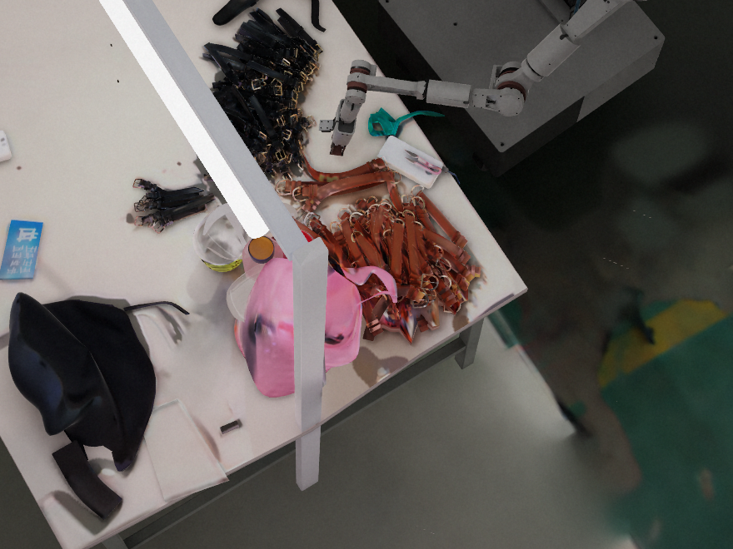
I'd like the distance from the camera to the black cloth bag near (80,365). 4.38 meters
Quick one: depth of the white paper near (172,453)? 4.41 meters
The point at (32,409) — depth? 4.45 meters
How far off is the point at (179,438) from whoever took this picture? 4.42 meters
